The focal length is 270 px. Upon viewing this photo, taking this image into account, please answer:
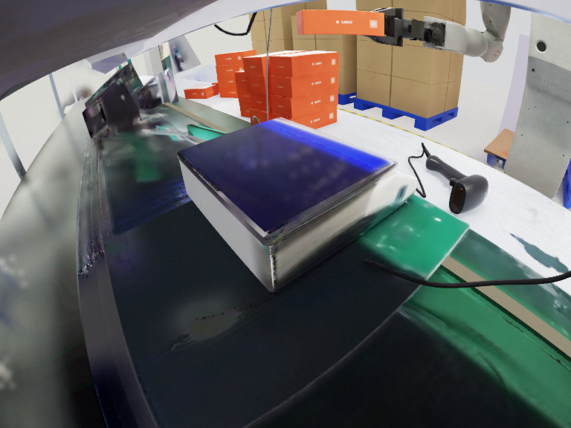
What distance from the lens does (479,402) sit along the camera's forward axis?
203 millimetres

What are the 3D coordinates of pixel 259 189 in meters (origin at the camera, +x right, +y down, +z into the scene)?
(-0.031, -0.030, 0.321)

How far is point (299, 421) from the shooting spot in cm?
22.8

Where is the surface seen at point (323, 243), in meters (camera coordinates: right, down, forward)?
(0.045, 0.035, 0.322)

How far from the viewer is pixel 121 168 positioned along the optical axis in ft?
2.527

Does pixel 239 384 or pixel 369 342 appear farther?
pixel 369 342

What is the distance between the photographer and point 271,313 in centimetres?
30.4

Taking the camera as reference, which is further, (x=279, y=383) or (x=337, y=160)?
(x=337, y=160)

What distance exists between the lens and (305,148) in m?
0.403

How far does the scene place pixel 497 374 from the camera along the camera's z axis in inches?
8.75

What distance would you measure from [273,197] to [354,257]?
0.147 m

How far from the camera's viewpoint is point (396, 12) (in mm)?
495

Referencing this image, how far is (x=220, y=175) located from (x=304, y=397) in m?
0.297

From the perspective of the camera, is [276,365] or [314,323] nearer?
[276,365]

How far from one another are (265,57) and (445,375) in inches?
31.42

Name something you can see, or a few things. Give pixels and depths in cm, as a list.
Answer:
- black handheld barcode scanner [470, 192]: 38.9 cm
- orange box [311, 19]: 46.3 cm

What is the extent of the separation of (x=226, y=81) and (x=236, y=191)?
1.073 metres

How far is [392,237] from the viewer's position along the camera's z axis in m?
0.387
